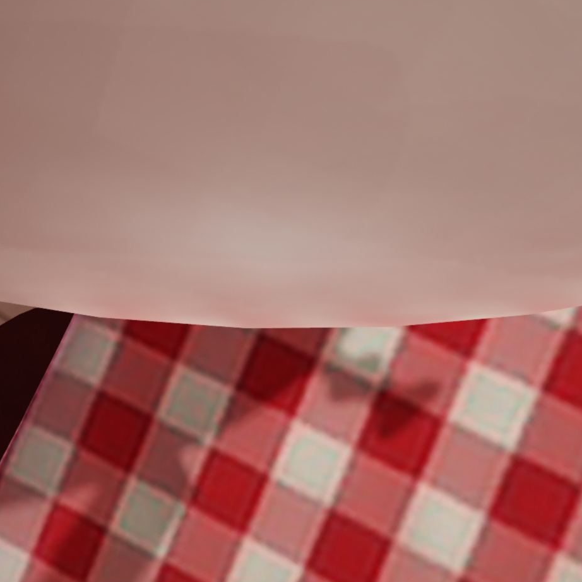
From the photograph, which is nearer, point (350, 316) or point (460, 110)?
point (460, 110)

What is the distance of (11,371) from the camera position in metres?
0.728

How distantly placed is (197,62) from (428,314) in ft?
0.093

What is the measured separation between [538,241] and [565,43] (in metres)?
0.013

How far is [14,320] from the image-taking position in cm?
73.1

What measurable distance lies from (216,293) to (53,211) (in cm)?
1.2

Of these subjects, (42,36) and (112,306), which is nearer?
(42,36)

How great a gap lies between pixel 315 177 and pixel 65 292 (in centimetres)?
2.0

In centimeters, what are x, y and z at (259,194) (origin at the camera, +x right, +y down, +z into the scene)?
(-0.1, -0.4, 2.6)

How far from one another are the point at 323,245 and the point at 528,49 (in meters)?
0.013

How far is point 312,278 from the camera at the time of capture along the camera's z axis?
0.034 metres

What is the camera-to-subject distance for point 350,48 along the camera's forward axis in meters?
0.019

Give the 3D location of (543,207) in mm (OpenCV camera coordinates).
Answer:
(10, -3, 28)

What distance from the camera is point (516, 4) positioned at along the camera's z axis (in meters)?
0.018

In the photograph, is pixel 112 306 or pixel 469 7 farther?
pixel 112 306

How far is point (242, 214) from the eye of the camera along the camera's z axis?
0.089ft

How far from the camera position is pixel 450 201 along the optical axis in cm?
2.7

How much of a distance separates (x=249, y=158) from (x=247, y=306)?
1.8 cm

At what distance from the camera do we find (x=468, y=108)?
0.021 metres

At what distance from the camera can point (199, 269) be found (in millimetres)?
33

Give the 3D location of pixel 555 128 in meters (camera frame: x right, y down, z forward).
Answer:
(0.008, -0.005, 0.023)
